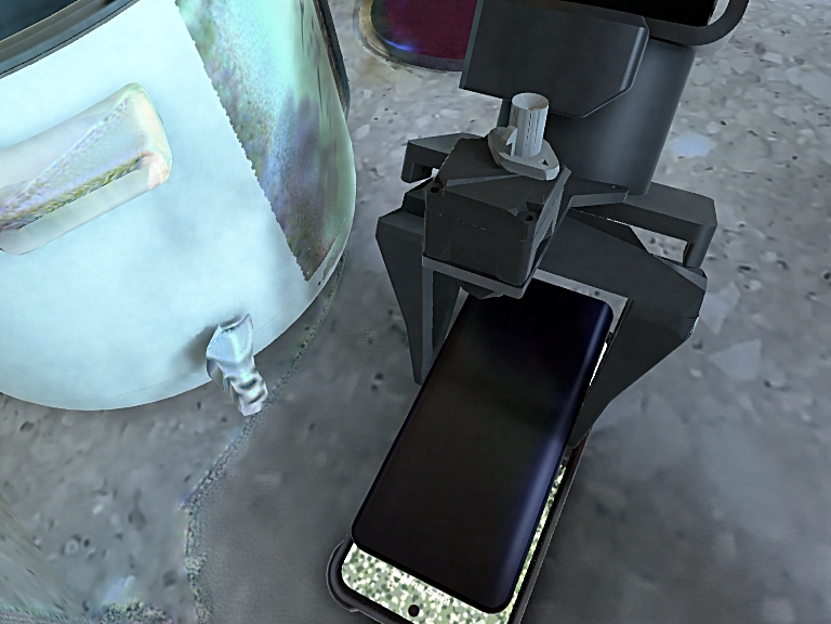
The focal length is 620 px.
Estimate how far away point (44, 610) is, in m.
0.25
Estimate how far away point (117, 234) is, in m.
0.22
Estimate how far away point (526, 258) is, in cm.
13.1
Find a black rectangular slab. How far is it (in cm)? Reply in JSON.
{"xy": [462, 456], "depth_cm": 24.6}
